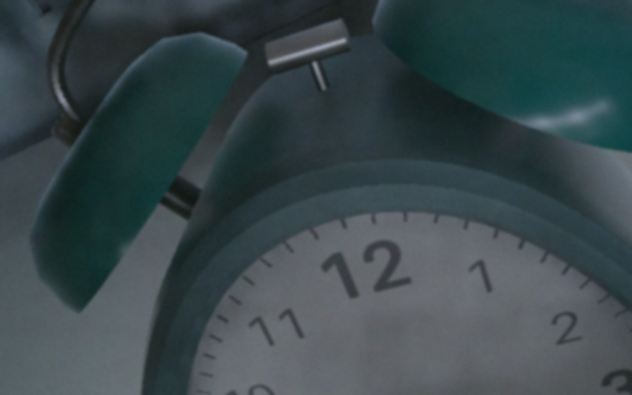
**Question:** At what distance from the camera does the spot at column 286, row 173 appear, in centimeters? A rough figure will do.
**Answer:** 8

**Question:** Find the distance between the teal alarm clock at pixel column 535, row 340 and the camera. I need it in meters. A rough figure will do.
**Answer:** 0.09

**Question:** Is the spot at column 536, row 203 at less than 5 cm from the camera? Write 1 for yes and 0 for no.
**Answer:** 0

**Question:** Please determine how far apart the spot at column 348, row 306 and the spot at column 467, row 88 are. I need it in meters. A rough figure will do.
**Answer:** 0.03

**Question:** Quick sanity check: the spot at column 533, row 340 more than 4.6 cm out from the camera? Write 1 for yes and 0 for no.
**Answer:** 1

